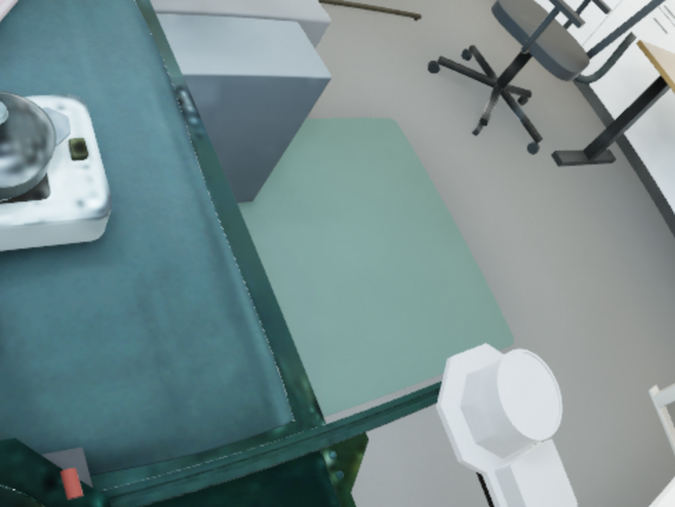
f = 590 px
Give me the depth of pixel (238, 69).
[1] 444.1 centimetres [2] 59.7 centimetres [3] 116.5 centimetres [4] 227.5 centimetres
3
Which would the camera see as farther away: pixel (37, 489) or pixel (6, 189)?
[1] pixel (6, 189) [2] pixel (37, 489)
1
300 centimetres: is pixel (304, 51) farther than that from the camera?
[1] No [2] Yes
1
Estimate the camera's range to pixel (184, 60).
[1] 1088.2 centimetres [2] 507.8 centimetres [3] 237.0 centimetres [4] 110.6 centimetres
4
